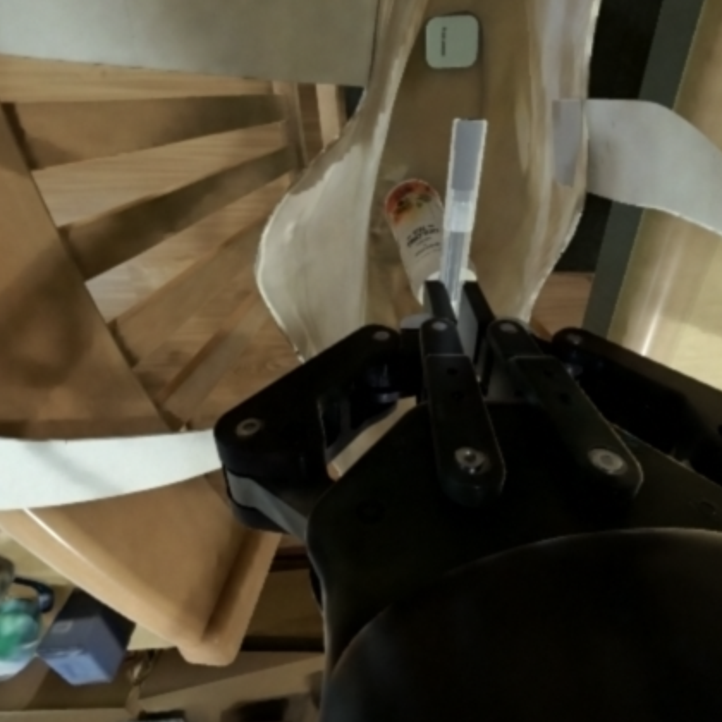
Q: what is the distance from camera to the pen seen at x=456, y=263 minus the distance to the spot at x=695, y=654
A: approx. 0.117 m
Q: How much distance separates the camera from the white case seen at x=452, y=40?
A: approx. 0.379 m
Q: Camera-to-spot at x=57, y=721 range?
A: approx. 1.427 m
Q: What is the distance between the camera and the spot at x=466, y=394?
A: approx. 0.089 m
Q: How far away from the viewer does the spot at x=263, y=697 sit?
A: approx. 1.476 m
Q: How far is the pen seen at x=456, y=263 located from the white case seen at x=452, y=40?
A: approx. 0.377 m
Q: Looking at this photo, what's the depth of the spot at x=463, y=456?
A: approx. 0.075 m
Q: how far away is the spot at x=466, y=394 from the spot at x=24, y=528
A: approx. 0.166 m
